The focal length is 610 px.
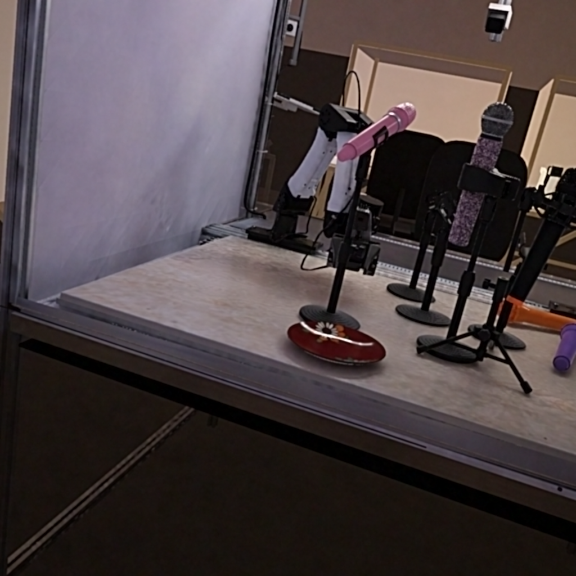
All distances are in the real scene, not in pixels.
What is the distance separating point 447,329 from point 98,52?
32.54 inches

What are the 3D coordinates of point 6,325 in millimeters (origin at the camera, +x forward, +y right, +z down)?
(1009, -466, 63)

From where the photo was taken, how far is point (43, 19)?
878 millimetres

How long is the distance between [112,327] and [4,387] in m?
0.249

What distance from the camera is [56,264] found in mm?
1106

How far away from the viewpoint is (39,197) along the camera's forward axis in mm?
1013

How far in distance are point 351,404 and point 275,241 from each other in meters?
0.822

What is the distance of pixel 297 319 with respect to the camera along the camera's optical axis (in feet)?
3.608

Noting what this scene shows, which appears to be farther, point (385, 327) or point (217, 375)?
point (385, 327)

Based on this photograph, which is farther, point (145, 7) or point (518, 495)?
point (145, 7)

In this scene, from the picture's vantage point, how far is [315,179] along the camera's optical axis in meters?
1.535

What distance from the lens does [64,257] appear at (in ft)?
3.691

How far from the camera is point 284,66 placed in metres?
1.843

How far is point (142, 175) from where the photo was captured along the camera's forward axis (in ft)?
4.300

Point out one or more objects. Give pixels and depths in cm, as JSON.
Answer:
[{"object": "dark red round plate", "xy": [323, 343], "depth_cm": 99.4}, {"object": "black tripod stand", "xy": [480, 352], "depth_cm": 104.2}, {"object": "pink microphone", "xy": [404, 116], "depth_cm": 107.8}, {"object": "glittery purple microphone", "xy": [486, 153], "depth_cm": 100.1}]

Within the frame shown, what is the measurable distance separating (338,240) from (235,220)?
67.7 centimetres

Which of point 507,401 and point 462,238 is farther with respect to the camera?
point 462,238

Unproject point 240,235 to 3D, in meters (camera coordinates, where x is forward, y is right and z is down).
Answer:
(1.674, -0.130, -0.143)
